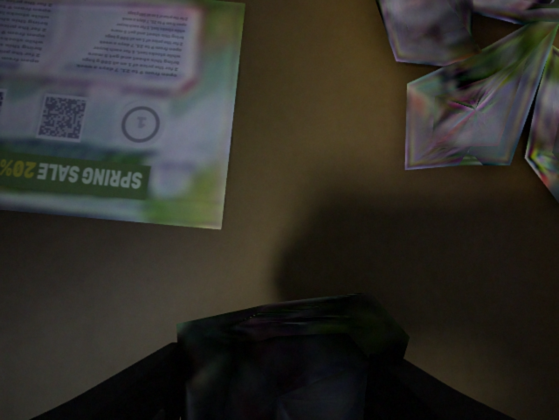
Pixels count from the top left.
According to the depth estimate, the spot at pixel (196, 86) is one hundred forty-five millimetres from the camera.
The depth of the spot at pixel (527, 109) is one hundred twenty-seven millimetres.
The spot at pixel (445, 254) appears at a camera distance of one hundred forty millimetres.
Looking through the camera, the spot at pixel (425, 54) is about one hundred thirty-five millimetres away.
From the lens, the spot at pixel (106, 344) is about one hundred thirty-six millimetres away.
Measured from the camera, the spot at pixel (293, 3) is one hundred fifty-one millimetres away.
